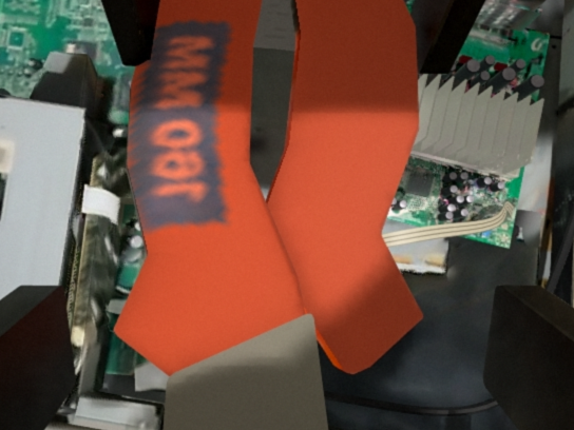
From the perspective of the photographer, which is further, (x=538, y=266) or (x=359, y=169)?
(x=538, y=266)

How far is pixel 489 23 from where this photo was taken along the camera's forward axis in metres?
0.277

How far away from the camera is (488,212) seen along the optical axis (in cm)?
26.5

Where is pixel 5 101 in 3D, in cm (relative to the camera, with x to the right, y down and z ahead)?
(-14.6, -5.9, 21.8)

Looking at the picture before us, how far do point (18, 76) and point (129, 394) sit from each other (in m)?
0.202

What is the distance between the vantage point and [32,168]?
8.45 inches

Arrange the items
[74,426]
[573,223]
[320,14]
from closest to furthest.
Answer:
[320,14]
[74,426]
[573,223]

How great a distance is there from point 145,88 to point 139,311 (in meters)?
0.056

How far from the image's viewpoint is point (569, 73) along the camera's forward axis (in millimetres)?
273

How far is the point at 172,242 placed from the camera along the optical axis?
0.094 m

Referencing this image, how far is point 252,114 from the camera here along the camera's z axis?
0.268 m

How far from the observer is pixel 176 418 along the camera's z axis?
0.078 meters

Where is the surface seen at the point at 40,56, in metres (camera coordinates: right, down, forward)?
(-0.151, -0.097, 0.257)

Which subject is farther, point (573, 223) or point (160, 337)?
point (573, 223)

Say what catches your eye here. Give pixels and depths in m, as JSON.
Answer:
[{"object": "orange handled pliers", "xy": [248, 422], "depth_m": 0.080}]

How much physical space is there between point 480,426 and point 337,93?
231 millimetres

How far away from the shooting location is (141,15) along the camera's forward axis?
0.333ft
